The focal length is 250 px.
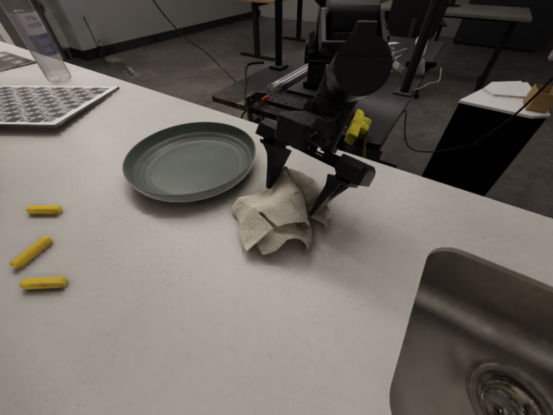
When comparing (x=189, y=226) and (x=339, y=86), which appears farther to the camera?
(x=189, y=226)

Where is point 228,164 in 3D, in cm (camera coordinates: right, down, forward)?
(-9.9, -8.8, 51.0)

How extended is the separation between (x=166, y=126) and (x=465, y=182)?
1326mm

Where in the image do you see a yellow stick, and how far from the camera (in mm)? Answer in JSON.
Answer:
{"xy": [46, 241], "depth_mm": 371}

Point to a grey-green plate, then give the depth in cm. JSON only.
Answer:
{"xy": [168, 172], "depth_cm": 49.3}

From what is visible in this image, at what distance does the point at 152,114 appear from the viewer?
27.02 inches

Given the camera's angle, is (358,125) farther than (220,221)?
Yes

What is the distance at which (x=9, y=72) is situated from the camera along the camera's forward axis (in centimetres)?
94.4

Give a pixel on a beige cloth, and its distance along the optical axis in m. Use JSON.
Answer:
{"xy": [277, 215], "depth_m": 0.358}

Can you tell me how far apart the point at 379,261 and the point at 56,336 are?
411 mm

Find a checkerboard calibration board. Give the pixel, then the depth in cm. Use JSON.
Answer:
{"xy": [41, 111], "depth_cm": 65.9}

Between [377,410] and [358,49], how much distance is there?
0.35 metres

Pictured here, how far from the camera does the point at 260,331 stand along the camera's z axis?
29.0cm

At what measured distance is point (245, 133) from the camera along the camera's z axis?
537 millimetres

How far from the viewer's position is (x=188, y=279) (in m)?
0.34

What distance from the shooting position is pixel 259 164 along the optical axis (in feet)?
1.71

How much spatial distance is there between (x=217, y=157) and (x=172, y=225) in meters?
0.19

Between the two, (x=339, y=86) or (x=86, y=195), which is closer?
(x=339, y=86)

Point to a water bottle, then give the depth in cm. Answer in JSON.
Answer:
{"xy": [24, 22], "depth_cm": 73.0}

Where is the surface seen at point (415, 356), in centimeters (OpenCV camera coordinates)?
(22.3, 23.9, 40.1)

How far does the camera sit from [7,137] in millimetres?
604

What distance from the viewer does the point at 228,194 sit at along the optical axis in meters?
0.46
